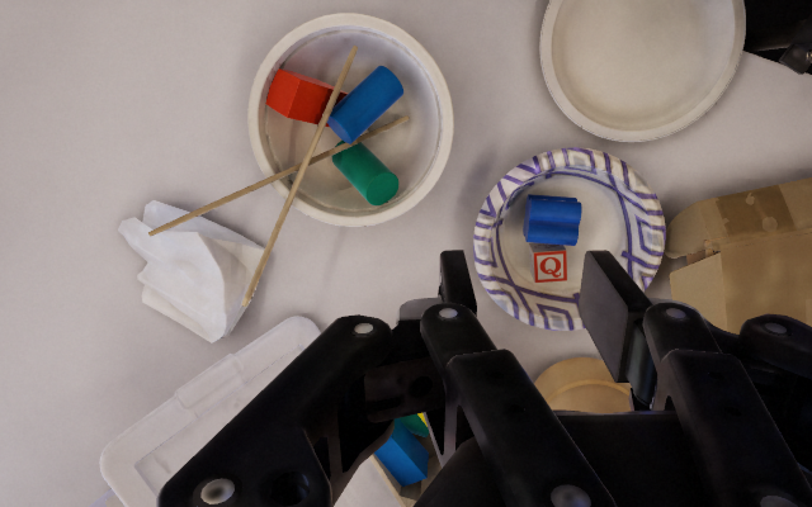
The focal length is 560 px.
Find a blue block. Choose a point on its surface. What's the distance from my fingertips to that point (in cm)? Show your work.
Where the fingertips would meet: at (519, 275), depth ≈ 17.0 cm
Blue block: at (553, 223), depth ≈ 45.0 cm
Ahead = object depth - fingertip depth = 45.0 - 17.0 = 28.0 cm
Right of the fingertips ≈ 8.4 cm
Down from the fingertips ≈ -3.1 cm
Distance = √(ahead² + right² + down²) = √(28.0² + 8.4² + (-3.1)²) = 29.4 cm
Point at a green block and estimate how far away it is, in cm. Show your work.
Pixel: (385, 186)
Edge pixels: (346, 149), (391, 198)
Apparent span = √((391 - 346)² + (198 - 149)²) = 67 px
True span ≈ 5.4 cm
Distance from the camera = focal length · true span / apparent span = 560 · 5.4 / 67 = 45.1 cm
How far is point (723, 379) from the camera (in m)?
0.093
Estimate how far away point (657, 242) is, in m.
0.444
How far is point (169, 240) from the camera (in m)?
0.478
